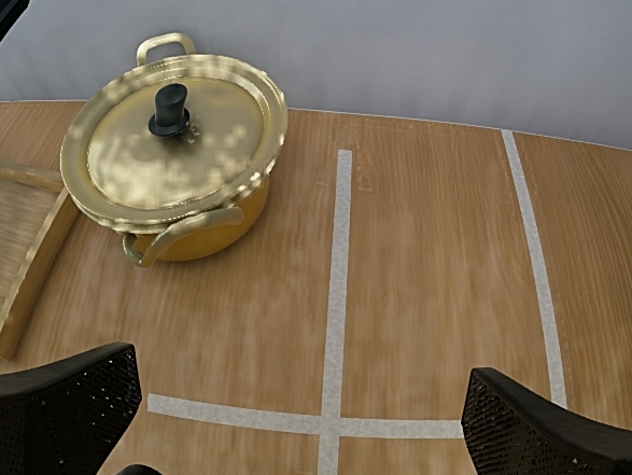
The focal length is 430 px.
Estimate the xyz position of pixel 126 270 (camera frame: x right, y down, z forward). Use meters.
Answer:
(-0.142, 0.025, 0.299)

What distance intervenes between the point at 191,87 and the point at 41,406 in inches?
10.53

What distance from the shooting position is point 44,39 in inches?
13.14

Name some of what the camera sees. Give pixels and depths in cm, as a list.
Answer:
- gold cookware [199,108]: 28.1 cm

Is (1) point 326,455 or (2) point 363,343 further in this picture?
(2) point 363,343

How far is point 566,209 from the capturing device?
339mm

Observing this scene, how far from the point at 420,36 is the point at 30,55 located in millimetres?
388

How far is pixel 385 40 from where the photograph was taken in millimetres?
321

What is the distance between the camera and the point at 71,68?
0.366 metres

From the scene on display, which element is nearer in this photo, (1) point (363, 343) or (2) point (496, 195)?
(1) point (363, 343)

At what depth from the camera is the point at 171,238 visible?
224 millimetres

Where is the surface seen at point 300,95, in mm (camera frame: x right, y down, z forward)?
(-15, -131, 380)

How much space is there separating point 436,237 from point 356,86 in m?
0.154

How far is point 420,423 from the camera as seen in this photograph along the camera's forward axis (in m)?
0.246

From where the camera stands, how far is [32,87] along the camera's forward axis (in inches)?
15.35

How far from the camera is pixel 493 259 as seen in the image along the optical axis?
31.1cm

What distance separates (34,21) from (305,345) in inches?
15.25

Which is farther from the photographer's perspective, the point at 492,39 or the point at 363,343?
the point at 492,39
